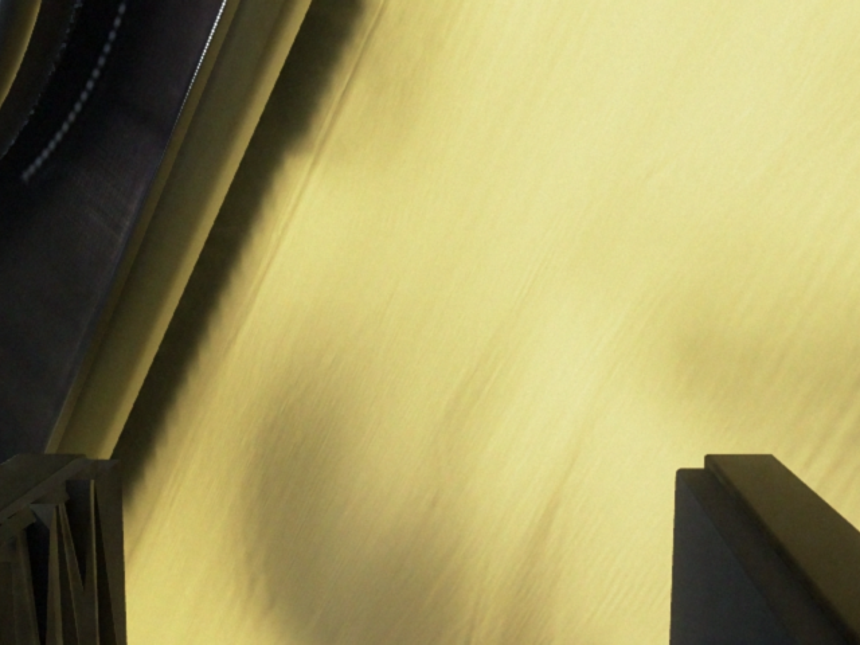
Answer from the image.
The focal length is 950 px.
In the photo, the point at x=12, y=399 is found to the left of the gripper.
Measured at the fingertips, my distance to the point at x=117, y=199 is 20.2 cm.
The left-right offset of the point at x=75, y=10 with respect to the end effector is 9.4 cm left.
The forward distance from the fingertips along the tool axis to the point at x=12, y=399 is 19.3 cm.
The along-axis distance from the fingertips to the point at x=75, y=10 works out to 16.7 cm.
